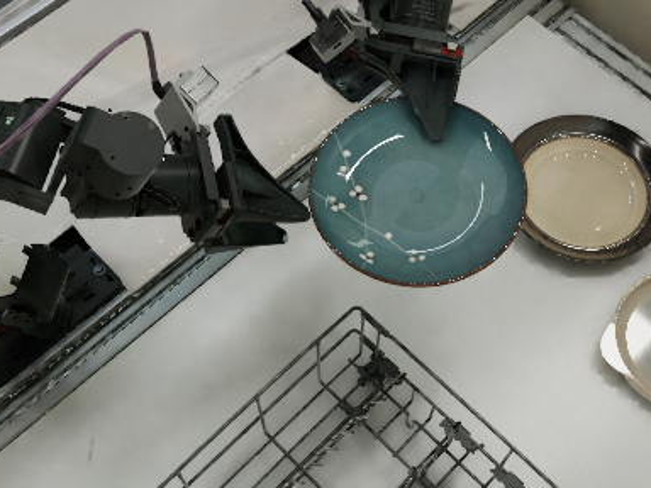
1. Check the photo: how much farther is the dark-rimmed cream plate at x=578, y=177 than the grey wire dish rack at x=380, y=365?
19.8 centimetres.
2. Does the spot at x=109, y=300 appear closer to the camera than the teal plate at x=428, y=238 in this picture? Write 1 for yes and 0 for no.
0
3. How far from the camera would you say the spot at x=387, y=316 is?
119.1 centimetres.
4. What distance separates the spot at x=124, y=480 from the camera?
110.3 centimetres.
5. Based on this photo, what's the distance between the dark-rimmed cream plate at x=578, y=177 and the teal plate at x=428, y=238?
44.7 centimetres.
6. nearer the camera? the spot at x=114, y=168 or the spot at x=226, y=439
The spot at x=114, y=168.
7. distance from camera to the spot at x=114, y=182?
75.3 centimetres.
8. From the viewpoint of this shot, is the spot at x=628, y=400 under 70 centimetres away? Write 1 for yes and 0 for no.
0
